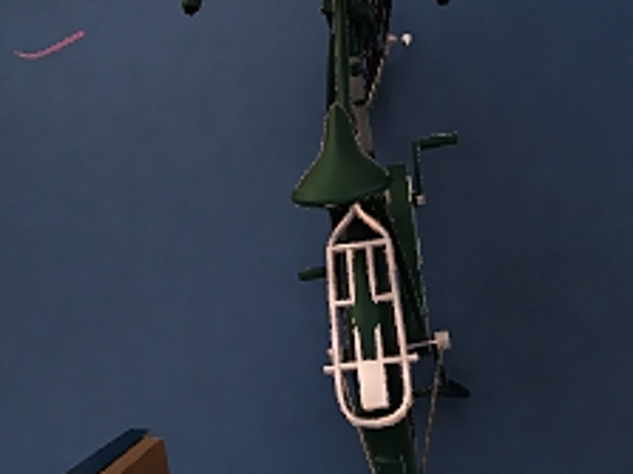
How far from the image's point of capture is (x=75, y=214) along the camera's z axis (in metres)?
0.26

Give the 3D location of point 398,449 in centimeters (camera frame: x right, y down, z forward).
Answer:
(1.6, 4.4, 12.4)

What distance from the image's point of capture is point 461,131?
23.0 cm

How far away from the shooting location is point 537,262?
20.4cm

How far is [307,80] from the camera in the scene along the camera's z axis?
10.03 inches

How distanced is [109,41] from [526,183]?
0.685ft

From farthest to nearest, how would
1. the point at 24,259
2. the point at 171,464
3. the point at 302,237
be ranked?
1. the point at 24,259
2. the point at 302,237
3. the point at 171,464

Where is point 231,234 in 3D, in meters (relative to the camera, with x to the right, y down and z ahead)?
(-0.032, -0.001, 0.235)

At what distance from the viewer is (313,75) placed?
0.837 ft

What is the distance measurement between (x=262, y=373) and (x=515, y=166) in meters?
0.12

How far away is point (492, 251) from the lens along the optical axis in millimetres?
209

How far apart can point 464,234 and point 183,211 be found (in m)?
0.11

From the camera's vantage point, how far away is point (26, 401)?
0.754 feet

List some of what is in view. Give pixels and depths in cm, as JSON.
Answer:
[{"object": "small green model bicycle", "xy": [378, 319], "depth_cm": 12.5}]

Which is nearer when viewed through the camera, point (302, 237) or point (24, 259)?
point (302, 237)

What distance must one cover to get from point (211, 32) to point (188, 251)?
10.5cm

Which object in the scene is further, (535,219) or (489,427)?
(535,219)

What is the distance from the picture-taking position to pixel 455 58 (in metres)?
0.24
